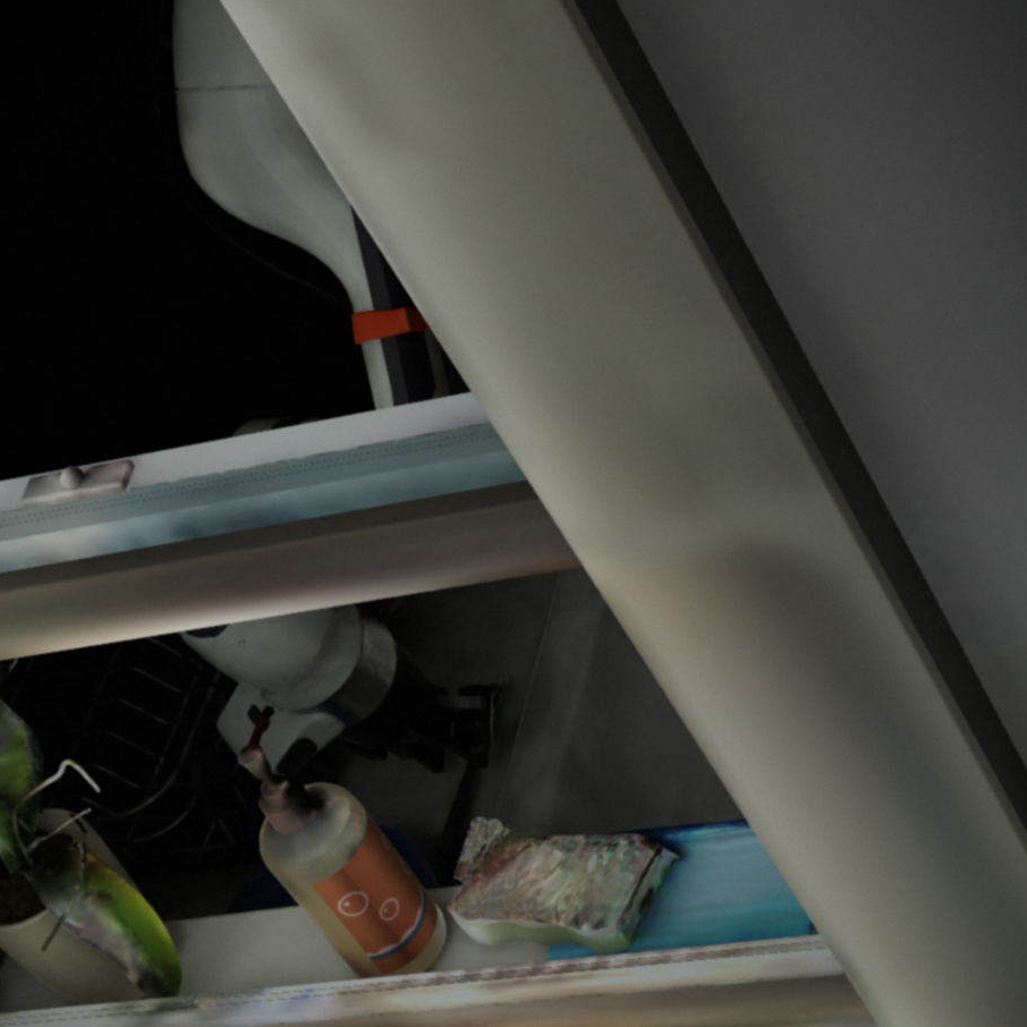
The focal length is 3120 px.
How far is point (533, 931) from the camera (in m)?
1.731
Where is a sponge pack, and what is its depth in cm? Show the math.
Location: (558, 901)
Opposite edges: (556, 944), (568, 835)
Size in pixels = √((568 − 556)² + (944 − 835)²) = 110 px
Physical size ≈ 6.5 cm
Distance = focal length × physical size ÷ size in pixels = 3120 × 6.5 ÷ 110 = 184.4 cm
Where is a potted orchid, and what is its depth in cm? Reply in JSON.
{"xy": [81, 911], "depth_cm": 176.7}
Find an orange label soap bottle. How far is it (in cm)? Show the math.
Location: (388, 933)
Opposite edges: (313, 920), (397, 851)
Size in pixels = √((397 − 313)² + (920 − 851)²) = 109 px
Physical size ≈ 6.1 cm
Distance = focal length × physical size ÷ size in pixels = 3120 × 6.1 ÷ 109 = 174.6 cm
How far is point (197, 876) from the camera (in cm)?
231.0
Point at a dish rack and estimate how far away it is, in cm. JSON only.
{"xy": [208, 781], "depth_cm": 218.3}
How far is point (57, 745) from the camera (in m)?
2.443
